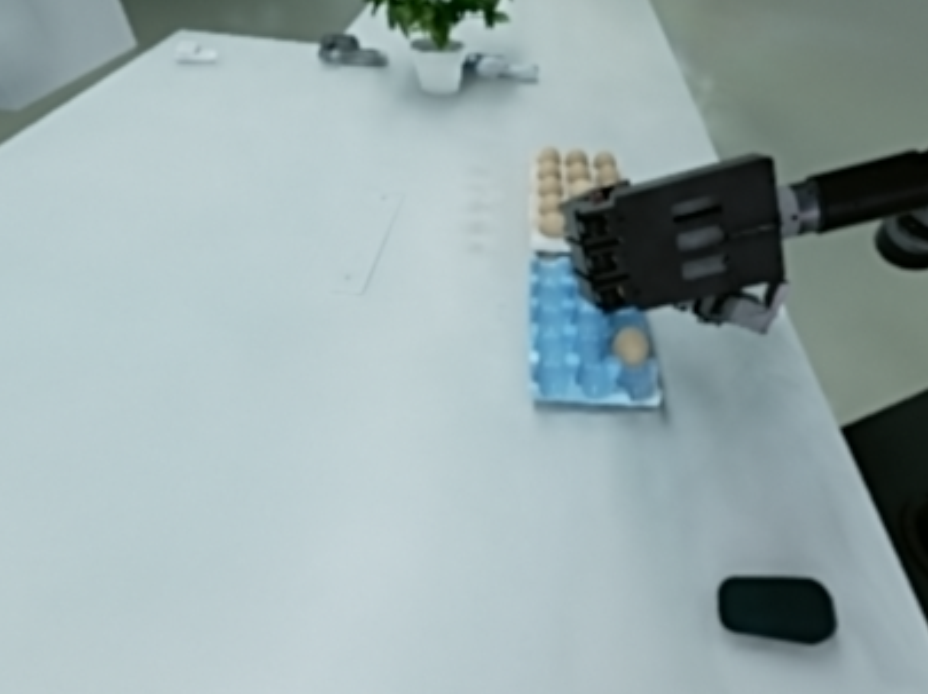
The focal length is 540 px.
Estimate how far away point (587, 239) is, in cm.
46.3
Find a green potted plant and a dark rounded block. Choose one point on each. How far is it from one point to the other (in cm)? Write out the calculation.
Green potted plant: pixel (441, 65), depth ≈ 114.1 cm
Dark rounded block: pixel (750, 601), depth ≈ 43.9 cm
Difference across the image ≈ 86.4 cm
Depth difference = 114.1 − 43.9 = 70.2 cm
Straight-line distance = √(difference across the image² + depth difference²) = √(86.4² + 70.2²) = 111.3 cm
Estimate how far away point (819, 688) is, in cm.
43.0
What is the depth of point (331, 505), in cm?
50.1
